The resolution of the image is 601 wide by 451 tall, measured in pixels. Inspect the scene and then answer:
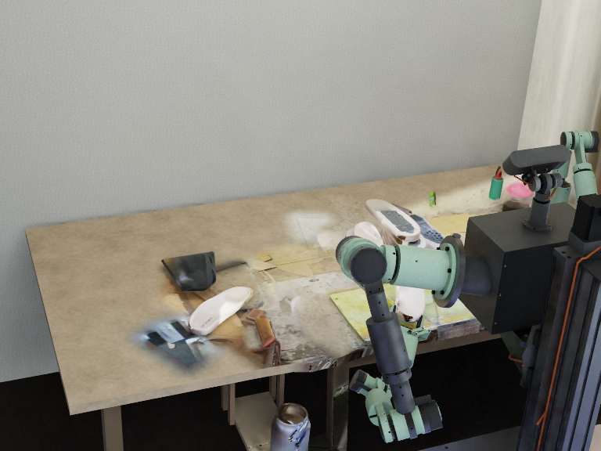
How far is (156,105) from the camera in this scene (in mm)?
3322

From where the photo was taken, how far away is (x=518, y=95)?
12.595 feet

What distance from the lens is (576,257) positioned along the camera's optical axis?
80.93 inches

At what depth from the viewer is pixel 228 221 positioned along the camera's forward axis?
3415 mm

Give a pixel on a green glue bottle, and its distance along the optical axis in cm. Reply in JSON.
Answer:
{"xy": [496, 181], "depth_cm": 358.6}

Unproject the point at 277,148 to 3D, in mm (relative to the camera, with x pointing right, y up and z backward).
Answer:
(-84, 282, -3570)

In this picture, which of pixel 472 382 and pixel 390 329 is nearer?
pixel 390 329

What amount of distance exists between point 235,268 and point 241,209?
1.292ft

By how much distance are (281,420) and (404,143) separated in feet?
4.621

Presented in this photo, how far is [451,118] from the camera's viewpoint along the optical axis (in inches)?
148.80

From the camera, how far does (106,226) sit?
3353mm

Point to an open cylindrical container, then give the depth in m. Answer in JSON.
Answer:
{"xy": [287, 431], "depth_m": 2.693}

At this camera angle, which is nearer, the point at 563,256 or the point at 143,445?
the point at 563,256

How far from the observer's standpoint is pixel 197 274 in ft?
9.897

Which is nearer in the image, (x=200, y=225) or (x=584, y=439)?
(x=584, y=439)

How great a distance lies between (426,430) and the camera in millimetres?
2206

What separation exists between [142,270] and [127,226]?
11.43 inches

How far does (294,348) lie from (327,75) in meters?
1.139

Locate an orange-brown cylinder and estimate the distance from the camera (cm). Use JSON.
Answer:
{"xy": [267, 333], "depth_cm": 278.1}

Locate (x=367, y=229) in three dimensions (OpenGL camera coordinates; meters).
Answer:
(0.222, -0.012, -3.239)
